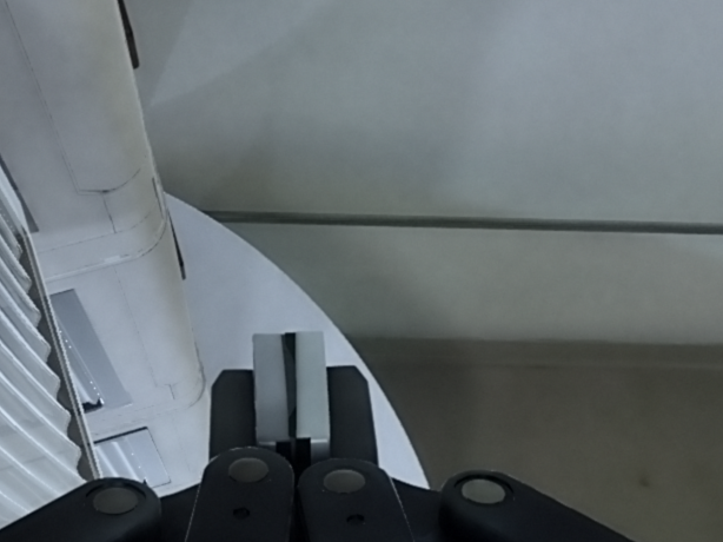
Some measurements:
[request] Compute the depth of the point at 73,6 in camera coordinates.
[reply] 26.9 centimetres.
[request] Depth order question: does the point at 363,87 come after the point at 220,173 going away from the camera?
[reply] No.
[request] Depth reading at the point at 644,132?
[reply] 101.2 centimetres.
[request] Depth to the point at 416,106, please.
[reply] 96.3 centimetres.
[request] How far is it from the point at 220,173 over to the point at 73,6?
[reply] 82.0 centimetres.
